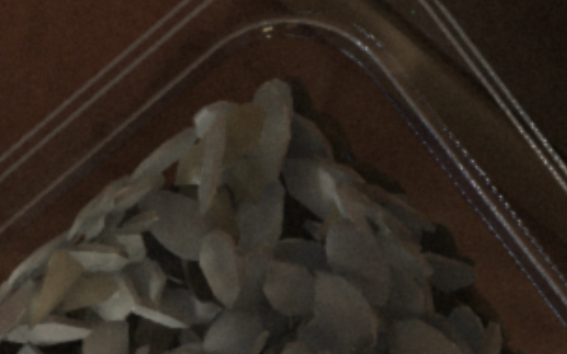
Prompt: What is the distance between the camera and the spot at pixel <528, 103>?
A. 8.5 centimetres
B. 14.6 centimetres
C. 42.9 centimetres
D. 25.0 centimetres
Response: B

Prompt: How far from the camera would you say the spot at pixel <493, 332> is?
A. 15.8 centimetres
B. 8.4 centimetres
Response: A

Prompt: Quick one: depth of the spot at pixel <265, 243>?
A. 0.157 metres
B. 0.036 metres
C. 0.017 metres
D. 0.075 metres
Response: A

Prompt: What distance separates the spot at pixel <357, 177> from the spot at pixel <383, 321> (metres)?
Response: 0.028 metres

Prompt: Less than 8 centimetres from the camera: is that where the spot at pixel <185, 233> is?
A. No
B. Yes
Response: A

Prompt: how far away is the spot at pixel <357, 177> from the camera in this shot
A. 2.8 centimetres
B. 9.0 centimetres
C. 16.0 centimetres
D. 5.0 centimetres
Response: C

